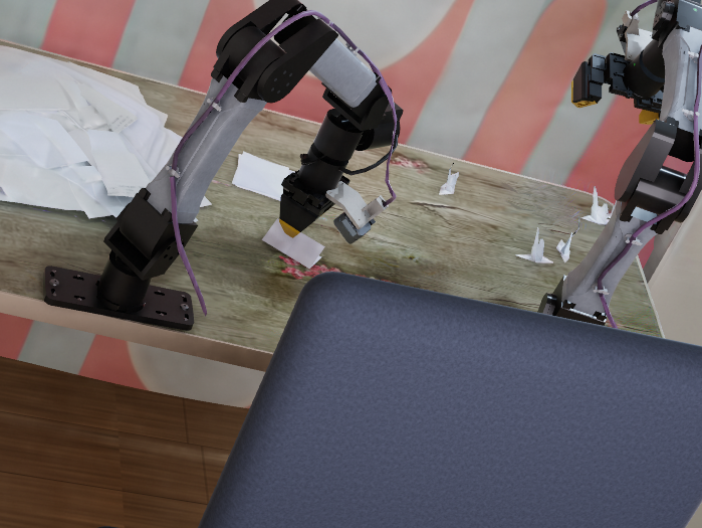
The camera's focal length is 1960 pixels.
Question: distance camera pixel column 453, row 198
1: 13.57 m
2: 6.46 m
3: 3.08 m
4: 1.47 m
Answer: 3

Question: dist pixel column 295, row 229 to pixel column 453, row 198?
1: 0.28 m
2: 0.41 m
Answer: 2

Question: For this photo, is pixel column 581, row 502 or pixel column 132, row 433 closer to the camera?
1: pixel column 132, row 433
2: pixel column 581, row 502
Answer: 2

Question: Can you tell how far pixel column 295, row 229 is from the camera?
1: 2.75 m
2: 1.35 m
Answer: 1

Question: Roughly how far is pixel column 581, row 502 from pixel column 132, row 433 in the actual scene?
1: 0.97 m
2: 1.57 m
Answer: 2

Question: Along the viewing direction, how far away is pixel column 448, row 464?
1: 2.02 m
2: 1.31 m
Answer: 1

